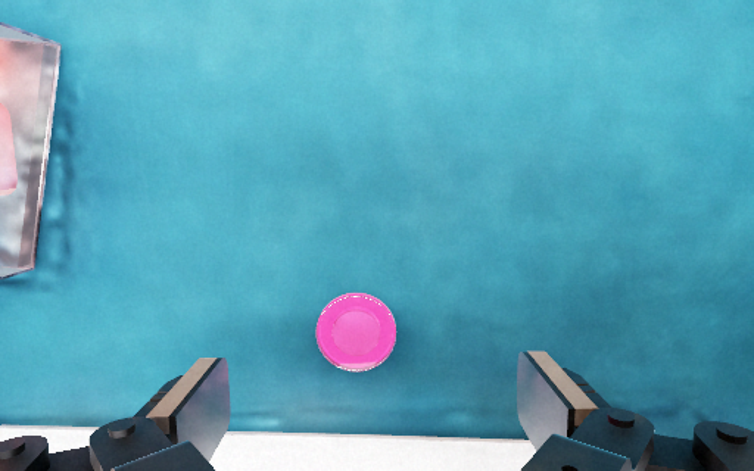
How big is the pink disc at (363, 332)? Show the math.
Actual size: about 2.9 cm
Opposite edges: (316, 332), (396, 332)
Apparent size = 396 - 316 = 80 px
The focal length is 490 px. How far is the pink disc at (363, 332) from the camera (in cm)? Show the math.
Distance = focal length * actual size / apparent size = 490 * 2.9 / 80 = 17.8 cm
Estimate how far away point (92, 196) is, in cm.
18.1
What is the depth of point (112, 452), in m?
0.09
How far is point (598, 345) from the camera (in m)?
0.19
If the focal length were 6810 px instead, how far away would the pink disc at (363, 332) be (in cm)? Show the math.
Distance = focal length * actual size / apparent size = 6810 * 2.9 / 80 = 246.9 cm
